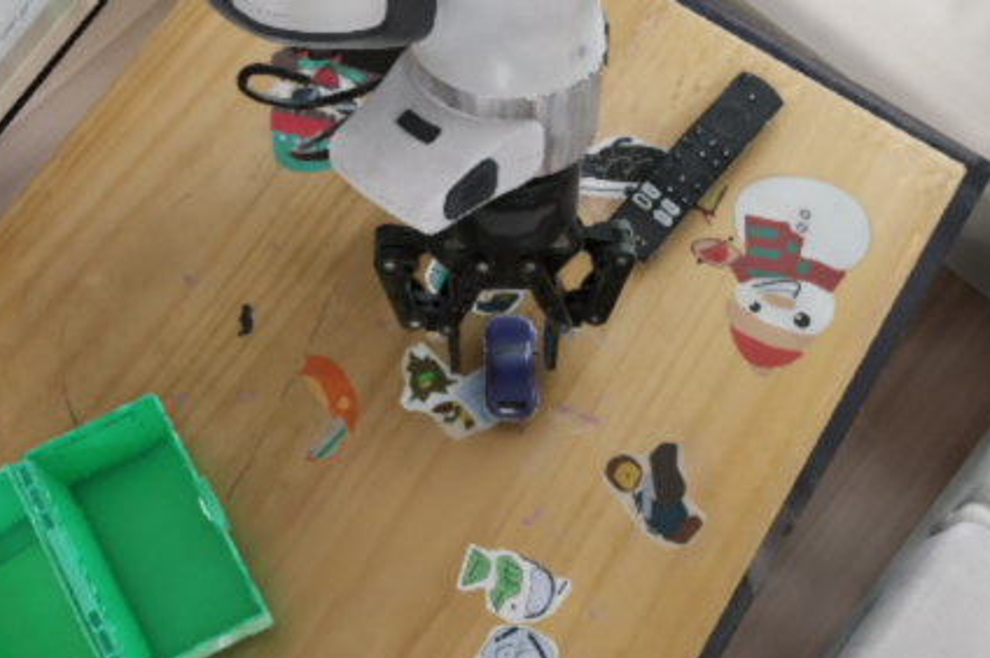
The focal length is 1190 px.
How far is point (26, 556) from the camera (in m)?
0.667
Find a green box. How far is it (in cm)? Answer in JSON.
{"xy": [110, 556], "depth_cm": 67.9}
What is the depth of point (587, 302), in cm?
67.4
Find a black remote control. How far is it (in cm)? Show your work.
Pixel: (652, 225)
Edges: (672, 145), (714, 181)
Apparent span = sqrt((714 - 672)^2 + (181 - 145)^2) = 55 px
True span: about 3.7 cm
Depth = focal length * true span / apparent span = 1190 * 3.7 / 55 = 80.1 cm
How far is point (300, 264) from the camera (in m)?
0.742
